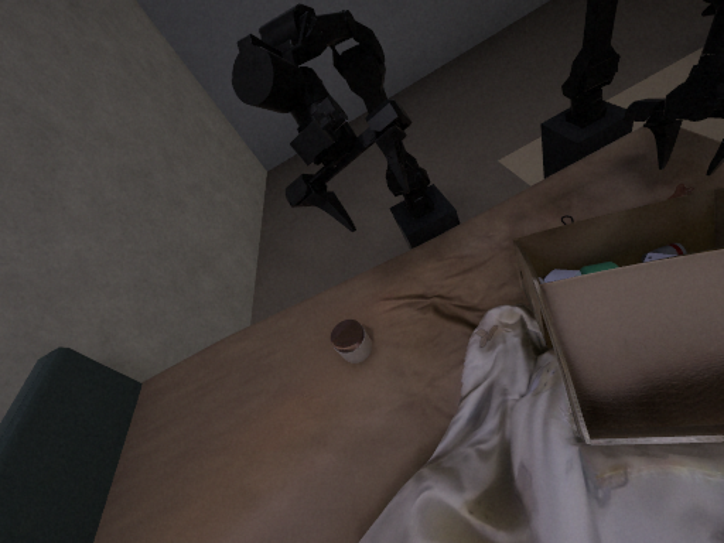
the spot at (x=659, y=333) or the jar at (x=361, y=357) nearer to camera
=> Of the spot at (x=659, y=333) and the jar at (x=361, y=357), the one in front from the camera's view is the spot at (x=659, y=333).
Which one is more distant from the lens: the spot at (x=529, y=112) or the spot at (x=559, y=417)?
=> Between the spot at (x=559, y=417) and the spot at (x=529, y=112), the one that lies farther from the camera is the spot at (x=529, y=112).
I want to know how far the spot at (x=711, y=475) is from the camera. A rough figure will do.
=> Measured from the camera, the spot at (x=711, y=475) is 27 cm away.
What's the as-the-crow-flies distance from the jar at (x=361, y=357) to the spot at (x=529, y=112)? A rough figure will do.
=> The jar at (x=361, y=357) and the spot at (x=529, y=112) sit about 164 cm from each other.
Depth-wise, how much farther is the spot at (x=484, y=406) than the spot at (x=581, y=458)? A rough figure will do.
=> In this image, the spot at (x=484, y=406) is behind the spot at (x=581, y=458) by roughly 16 cm.
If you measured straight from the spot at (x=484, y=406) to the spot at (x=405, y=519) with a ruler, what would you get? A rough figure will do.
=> The distance separating the spot at (x=484, y=406) and the spot at (x=405, y=519) is roughly 18 cm.
